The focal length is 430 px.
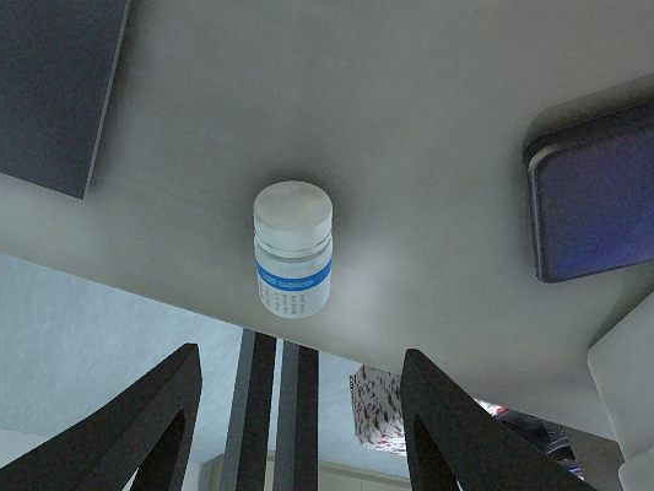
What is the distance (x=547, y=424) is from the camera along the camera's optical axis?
1444mm

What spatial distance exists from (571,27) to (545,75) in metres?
0.014

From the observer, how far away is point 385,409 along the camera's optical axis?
164.6cm

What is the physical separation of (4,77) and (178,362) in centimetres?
9.9

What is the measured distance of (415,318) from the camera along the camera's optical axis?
22.1cm

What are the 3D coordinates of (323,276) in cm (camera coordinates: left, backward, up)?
(0.1, -16.0, -1.2)

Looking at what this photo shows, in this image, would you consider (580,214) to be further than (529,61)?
Yes

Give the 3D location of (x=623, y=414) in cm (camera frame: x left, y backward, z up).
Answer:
(-14.2, -20.9, -8.1)

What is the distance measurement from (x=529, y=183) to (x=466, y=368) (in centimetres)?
14.6

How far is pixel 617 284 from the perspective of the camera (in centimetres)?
20.2

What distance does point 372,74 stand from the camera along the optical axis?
0.424 ft

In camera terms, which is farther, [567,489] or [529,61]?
[529,61]

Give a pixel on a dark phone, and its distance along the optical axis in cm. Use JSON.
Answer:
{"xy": [650, 155], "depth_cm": 14.0}

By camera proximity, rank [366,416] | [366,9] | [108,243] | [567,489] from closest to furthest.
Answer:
[567,489] < [366,9] < [108,243] < [366,416]

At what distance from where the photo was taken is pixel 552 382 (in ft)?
0.891

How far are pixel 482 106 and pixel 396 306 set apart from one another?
0.107 meters

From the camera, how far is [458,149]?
0.148 metres

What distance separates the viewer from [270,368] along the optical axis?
2.581 feet
